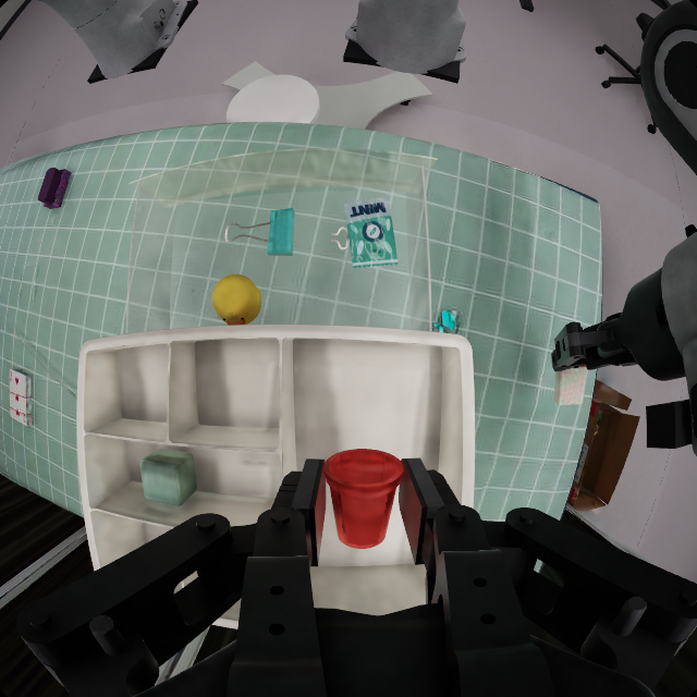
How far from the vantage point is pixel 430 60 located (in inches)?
13.33

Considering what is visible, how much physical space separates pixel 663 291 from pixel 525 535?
16.8cm

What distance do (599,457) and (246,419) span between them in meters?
1.25

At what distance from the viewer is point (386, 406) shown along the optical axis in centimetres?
18.1

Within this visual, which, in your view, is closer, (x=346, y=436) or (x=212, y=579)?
(x=212, y=579)

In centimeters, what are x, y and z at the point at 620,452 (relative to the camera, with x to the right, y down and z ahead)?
(91.4, 35.0, 83.3)

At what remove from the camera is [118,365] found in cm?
18.0

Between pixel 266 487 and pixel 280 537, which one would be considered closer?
pixel 280 537

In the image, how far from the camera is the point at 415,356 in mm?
180

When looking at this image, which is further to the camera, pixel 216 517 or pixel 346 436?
pixel 346 436

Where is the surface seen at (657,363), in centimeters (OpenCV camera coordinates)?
(19.6, 0.9, 14.9)

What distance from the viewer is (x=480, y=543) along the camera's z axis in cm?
6.3

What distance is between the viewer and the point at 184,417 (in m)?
0.16

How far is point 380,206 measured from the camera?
0.23m

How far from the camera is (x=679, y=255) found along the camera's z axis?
117mm

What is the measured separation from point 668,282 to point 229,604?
24.0 cm
